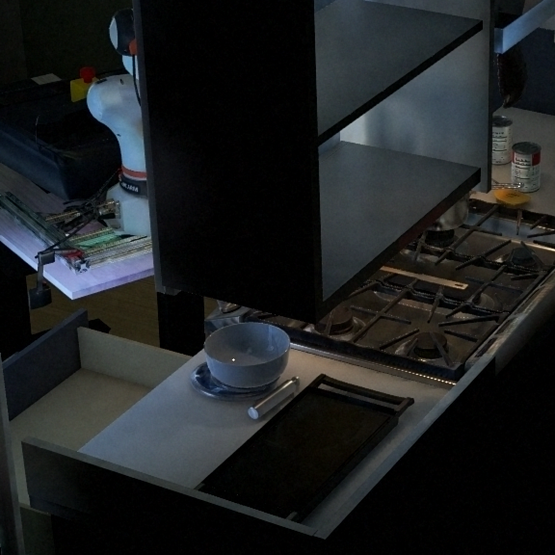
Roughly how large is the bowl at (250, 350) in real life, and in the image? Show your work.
Actual size ≈ 16.9 cm
Opposite edges: (205, 355), (288, 355)
Size in the image = 288 - 205 = 83 px
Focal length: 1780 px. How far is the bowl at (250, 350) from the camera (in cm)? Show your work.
Depth = focal length * actual size / size in the image = 1780 * 16.9 / 83 = 362.4 cm
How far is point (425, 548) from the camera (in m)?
3.53
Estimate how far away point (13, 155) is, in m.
4.49
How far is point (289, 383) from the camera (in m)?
3.68
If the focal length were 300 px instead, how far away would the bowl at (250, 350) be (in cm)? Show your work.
Depth = focal length * actual size / size in the image = 300 * 16.9 / 83 = 61.1 cm
